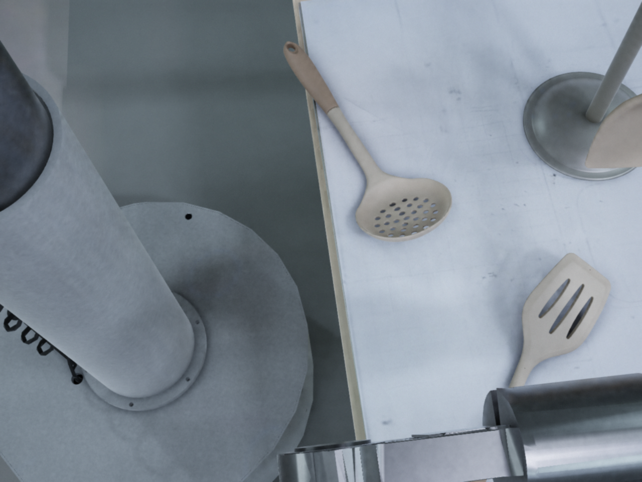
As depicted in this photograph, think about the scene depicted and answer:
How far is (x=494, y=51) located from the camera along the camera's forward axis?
3.038 feet

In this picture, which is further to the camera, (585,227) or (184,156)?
(184,156)

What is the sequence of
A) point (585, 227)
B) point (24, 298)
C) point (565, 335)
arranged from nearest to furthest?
point (24, 298) < point (565, 335) < point (585, 227)

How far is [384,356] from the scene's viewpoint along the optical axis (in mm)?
773

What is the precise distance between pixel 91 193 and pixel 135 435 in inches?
21.37

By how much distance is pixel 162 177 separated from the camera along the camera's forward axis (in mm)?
1593

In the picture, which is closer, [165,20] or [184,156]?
[184,156]

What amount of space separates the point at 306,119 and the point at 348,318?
91.8 cm

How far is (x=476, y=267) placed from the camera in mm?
810

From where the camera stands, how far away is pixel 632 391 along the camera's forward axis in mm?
434

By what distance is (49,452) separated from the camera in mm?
1098

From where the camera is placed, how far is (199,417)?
1113mm

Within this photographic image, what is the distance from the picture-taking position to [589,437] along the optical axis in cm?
41.5

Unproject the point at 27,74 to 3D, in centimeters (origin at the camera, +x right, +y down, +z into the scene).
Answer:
(-67.3, -38.2, 171.7)

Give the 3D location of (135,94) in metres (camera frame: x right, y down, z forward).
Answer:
(-0.416, -0.330, 1.683)

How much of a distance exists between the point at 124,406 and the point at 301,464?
76.8 cm

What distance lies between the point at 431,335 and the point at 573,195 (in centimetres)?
23.4
